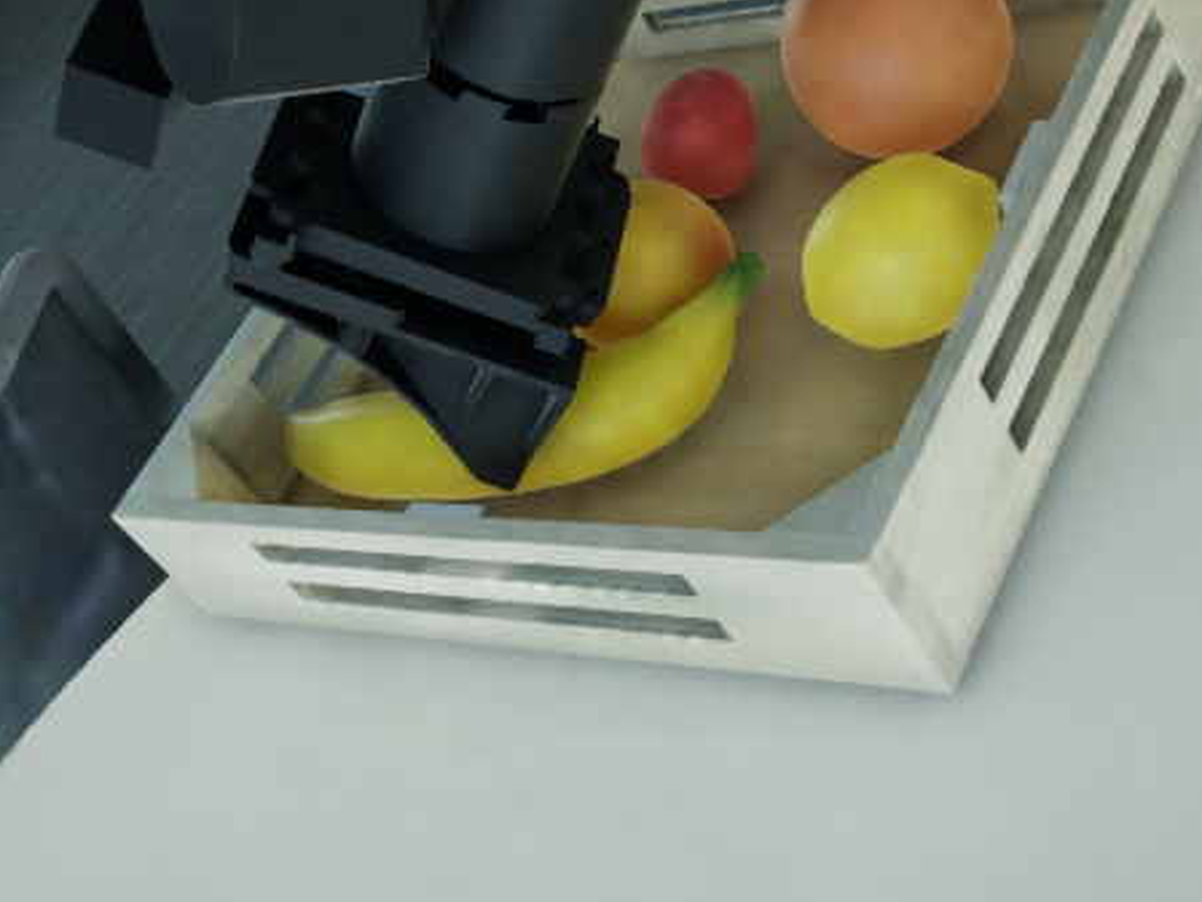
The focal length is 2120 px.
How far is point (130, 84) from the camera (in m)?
0.516
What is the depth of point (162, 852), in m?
0.666
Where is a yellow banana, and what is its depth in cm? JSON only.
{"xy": [366, 436], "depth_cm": 67.4}
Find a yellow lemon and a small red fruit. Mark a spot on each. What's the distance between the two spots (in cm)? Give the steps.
Yellow lemon: at (884, 280), depth ~ 60.6 cm
Small red fruit: at (712, 119), depth ~ 70.5 cm
Difference in the image plane ~ 8.1 cm
Depth difference = 70.5 - 60.6 = 9.9 cm
Distance = sqrt(difference in the image plane**2 + depth difference**2) = sqrt(8.1**2 + 9.9**2) = 12.8 cm
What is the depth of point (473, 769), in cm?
62.2
